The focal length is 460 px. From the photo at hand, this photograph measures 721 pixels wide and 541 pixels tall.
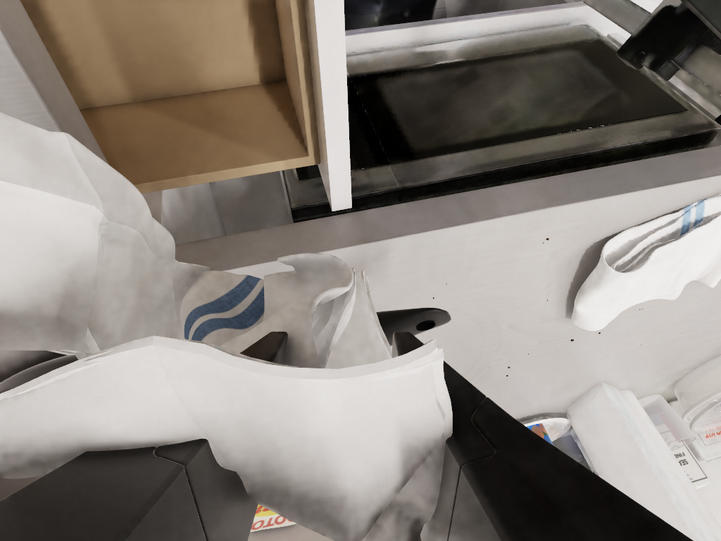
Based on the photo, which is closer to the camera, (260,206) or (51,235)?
(51,235)

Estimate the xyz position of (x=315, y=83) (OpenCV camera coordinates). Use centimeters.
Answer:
(-3.3, -13.7, 33.9)

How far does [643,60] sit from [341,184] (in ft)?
0.79

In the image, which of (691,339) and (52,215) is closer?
(52,215)

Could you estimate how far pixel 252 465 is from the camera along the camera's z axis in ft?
0.22

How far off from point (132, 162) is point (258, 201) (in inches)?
18.41

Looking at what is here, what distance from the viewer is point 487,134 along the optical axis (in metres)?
0.55

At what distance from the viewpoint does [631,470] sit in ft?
2.50

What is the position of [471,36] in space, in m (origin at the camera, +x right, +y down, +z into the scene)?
(0.168, -0.356, 0.702)

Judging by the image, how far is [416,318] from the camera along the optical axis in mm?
316

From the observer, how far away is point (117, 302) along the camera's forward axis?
0.12 meters

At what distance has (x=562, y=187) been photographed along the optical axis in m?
0.42

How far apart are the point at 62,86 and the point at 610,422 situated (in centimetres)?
88.5

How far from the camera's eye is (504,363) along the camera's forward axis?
2.117 ft

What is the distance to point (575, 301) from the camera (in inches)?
20.63

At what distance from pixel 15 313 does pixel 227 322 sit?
0.333 feet

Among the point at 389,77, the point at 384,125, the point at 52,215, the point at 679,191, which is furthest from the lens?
the point at 389,77
